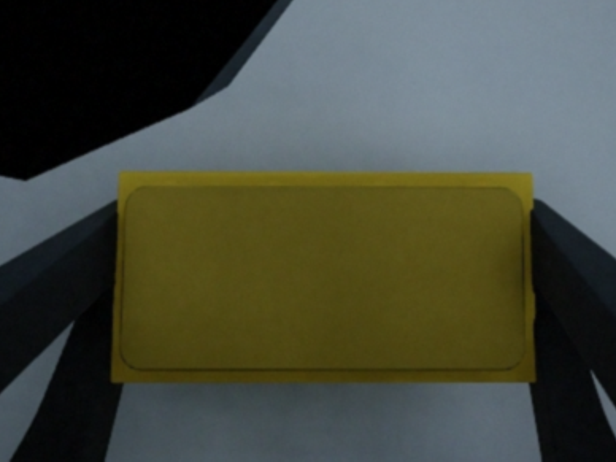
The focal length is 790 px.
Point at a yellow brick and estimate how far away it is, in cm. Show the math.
Position in the image: (219, 272)
Edges: (116, 277), (531, 277)
Apparent size = 531 - 116 = 415 px
Physical size ≈ 6.0 cm
Distance = focal length * physical size / apparent size = 790 * 6.0 / 415 = 11.4 cm
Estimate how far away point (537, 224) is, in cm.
11.6
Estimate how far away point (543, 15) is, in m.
0.176
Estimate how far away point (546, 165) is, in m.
0.173
